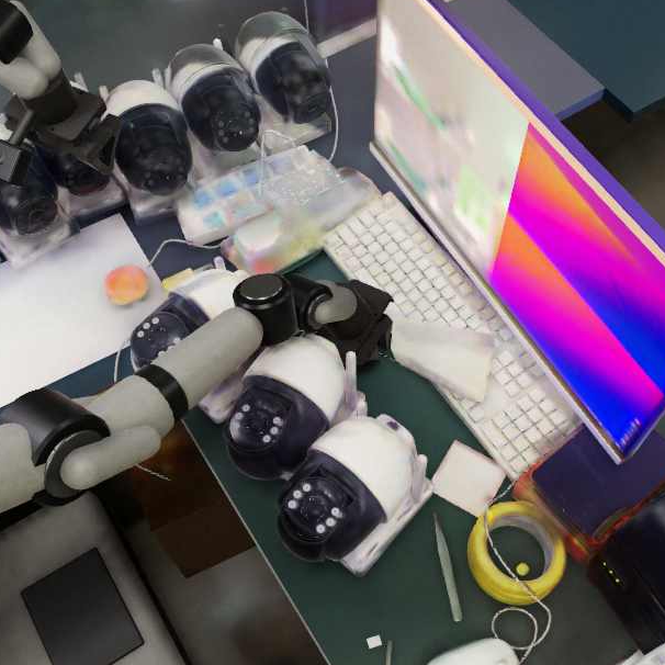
i need the depth for pixel (171, 48)
145.4 centimetres
What's the as-the-crow-flies distance from the slim pointed utensil at (450, 577) to the monitor at (568, 308)?
34.0 centimetres
Work out how far the slim pointed utensil at (450, 577) is from the camera's viewpoint.
99.7 centimetres
So which is further, the monitor at (568, 308) or the translucent plastic bag at (341, 196)?
the translucent plastic bag
Pixel (106, 549): how much farther than pixel (179, 145)?
42.2 centimetres
Checking: how far is pixel (612, 560) from my camera right now?
93.0 centimetres
Could you figure out which of pixel (214, 438) and pixel (168, 549) is farther away?
pixel (168, 549)
Distance of pixel (463, 300) from camera < 200 centimetres?
yes
